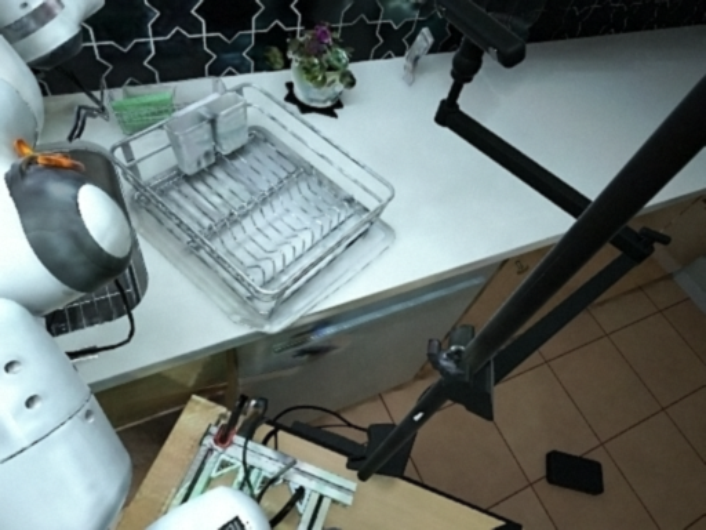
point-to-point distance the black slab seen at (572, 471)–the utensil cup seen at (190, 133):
1603 mm.
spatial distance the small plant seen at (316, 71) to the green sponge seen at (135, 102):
357 mm.
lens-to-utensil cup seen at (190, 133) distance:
836 mm.
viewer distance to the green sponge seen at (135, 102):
922 mm.
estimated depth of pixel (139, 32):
969 mm.
